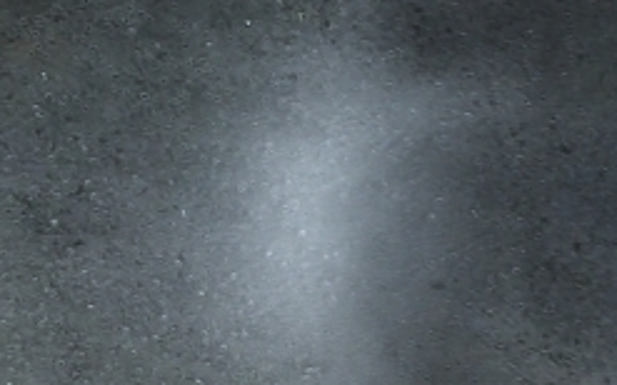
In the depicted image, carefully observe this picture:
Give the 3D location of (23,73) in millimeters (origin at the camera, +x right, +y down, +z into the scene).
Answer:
(-135, -57, 388)

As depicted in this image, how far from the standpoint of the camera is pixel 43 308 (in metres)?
0.405

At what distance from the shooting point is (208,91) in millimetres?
373

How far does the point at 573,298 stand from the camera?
1.169ft

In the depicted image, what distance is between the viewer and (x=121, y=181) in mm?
387

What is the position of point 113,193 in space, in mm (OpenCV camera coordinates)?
(-93, 0, 389)

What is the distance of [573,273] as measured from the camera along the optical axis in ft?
1.163

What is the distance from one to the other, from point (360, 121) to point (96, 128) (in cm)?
12.8

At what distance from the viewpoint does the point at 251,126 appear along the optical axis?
37.2 centimetres

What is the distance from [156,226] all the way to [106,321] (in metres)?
0.056

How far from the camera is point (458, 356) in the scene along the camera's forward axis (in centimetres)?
37.1

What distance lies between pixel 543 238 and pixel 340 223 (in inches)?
3.82

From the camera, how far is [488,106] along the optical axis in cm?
35.0

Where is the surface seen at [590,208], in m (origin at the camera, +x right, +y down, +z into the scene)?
(0.133, 0.008, 0.348)

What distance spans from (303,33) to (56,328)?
0.193 metres

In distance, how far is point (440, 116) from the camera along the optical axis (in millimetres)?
355

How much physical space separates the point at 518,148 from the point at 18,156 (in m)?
0.241

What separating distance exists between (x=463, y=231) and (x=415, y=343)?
6.1 cm
